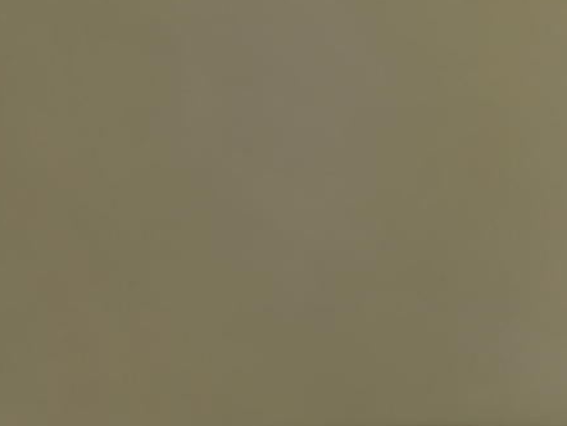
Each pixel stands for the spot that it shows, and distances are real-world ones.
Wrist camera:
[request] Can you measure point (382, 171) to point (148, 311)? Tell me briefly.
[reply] distance from point (382, 171) to point (148, 311) is roughly 1.6 in
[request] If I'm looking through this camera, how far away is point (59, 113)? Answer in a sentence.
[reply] In this image, the depth of point (59, 113) is roughly 8.5 in.
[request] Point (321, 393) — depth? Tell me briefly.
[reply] Point (321, 393) sits 8.5 in from the camera.
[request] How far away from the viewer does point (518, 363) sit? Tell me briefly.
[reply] The depth of point (518, 363) is 8.6 in.
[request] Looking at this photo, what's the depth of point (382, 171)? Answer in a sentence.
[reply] In this image, the depth of point (382, 171) is roughly 8.5 in.
